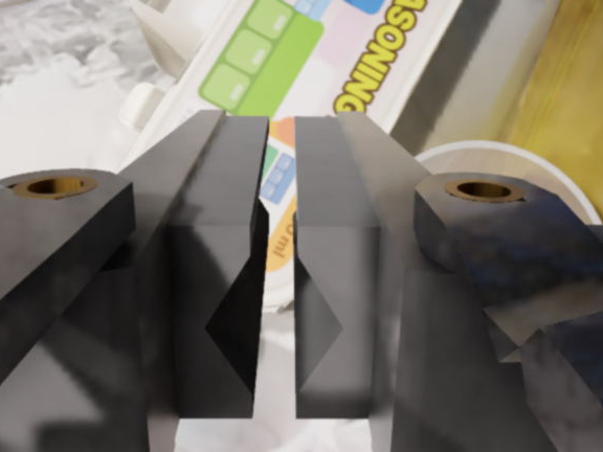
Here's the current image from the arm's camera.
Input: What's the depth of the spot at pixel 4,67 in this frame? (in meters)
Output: Around 0.333m.
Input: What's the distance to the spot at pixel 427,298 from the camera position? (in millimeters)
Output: I'd say 45mm.
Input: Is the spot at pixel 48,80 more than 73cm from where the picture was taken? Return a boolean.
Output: false
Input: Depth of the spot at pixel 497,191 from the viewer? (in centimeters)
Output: The depth is 4.8cm.
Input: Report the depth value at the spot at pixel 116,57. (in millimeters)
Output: Around 339mm.
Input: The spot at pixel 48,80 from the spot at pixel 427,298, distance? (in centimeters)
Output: Just about 33.4cm.
